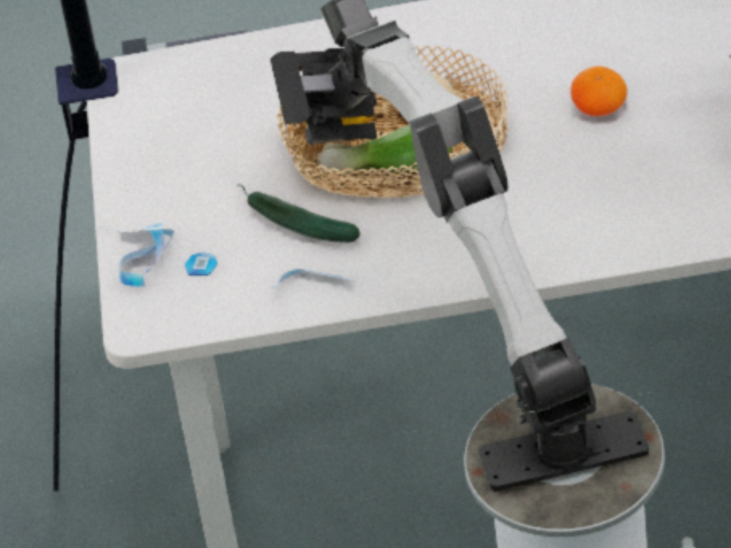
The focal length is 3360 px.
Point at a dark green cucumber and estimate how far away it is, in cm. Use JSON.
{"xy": [290, 221], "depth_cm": 439.5}
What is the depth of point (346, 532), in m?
5.034
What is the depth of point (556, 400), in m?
4.015
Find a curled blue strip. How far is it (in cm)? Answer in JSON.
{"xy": [137, 281], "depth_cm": 437.0}
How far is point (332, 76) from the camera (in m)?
4.342
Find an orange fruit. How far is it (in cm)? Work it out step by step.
Location: (591, 99)
Edge pixels: (569, 91), (627, 91)
Size in pixels = 627 - 569 = 58 px
Physical size ≈ 7.6 cm
Distance from the camera = focal length * physical size / size in pixels = 3360 * 7.6 / 58 = 440.3 cm
